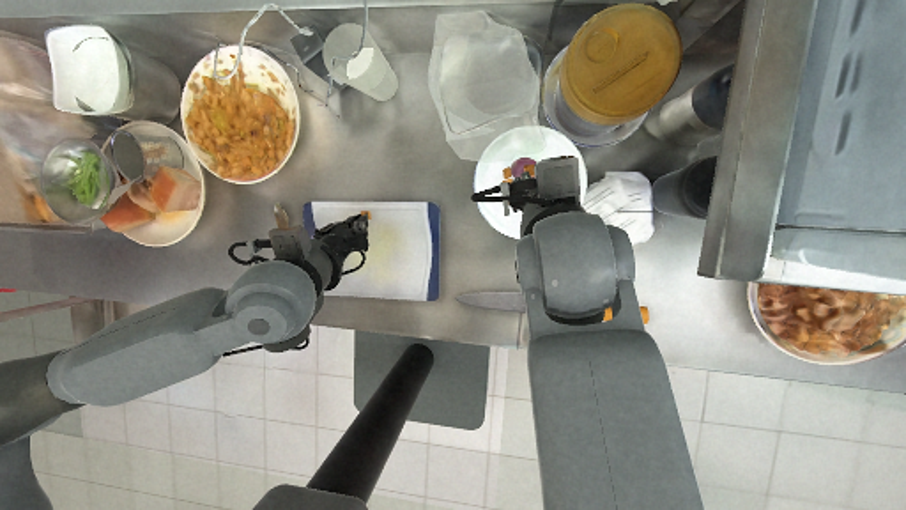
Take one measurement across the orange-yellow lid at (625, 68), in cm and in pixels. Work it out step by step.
Physical size ≈ 13.9 cm
Opposite edges: (582, 25), (658, 101)
Size in the image = √((658 − 582)² + (101 − 25)²) = 107 px
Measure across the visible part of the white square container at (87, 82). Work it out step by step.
Physical size ≈ 15.6 cm
Opposite edges: (85, 25), (93, 115)
Size in the image = √((93 − 85)² + (115 − 25)²) = 90 px
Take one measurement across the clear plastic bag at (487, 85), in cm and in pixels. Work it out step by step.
Physical size ≈ 17.8 cm
Opposite edges: (430, 92), (539, 80)
Size in the image = √((539 − 430)² + (92 − 80)²) = 110 px
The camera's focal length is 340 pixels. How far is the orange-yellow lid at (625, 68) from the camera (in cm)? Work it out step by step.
Distance = focal length × physical size / size in the image = 340 × 13.9 / 107 = 44.2 cm
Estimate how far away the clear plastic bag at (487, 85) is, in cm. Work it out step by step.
Distance = focal length × physical size / size in the image = 340 × 17.8 / 110 = 55.0 cm
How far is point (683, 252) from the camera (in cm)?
62.1
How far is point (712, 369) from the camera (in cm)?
63.9
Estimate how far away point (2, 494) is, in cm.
39.9
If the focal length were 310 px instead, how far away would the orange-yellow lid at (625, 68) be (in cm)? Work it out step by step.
Distance = focal length × physical size / size in the image = 310 × 13.9 / 107 = 40.3 cm
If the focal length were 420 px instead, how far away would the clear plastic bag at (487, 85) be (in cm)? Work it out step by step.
Distance = focal length × physical size / size in the image = 420 × 17.8 / 110 = 68.0 cm
